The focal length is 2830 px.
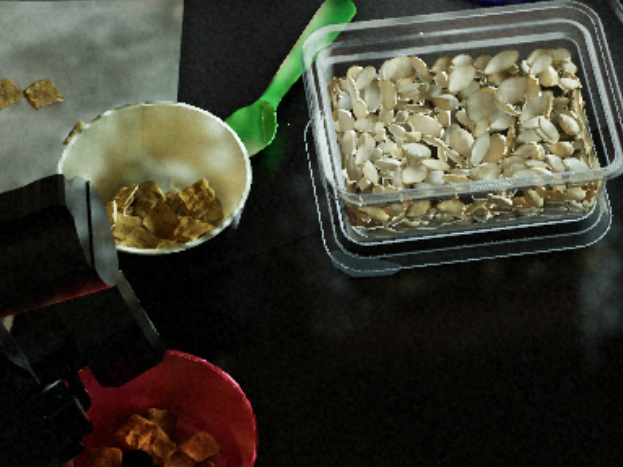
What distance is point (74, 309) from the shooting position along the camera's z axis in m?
1.471

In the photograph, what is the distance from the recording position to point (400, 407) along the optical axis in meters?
1.616

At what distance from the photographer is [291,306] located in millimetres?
1660

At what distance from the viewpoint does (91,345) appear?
1452mm

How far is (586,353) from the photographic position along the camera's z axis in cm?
163.9

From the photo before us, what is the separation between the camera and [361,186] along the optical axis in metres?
1.660

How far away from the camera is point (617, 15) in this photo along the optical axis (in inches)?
69.20

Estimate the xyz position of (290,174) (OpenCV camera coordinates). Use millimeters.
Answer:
(-13, -36, 1720)

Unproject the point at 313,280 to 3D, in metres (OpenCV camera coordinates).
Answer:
(0.001, 0.028, 1.671)

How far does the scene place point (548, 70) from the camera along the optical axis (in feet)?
5.590

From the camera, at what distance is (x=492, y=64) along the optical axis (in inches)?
67.01

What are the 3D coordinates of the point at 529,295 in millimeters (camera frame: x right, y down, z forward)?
(128, 36, 1664)
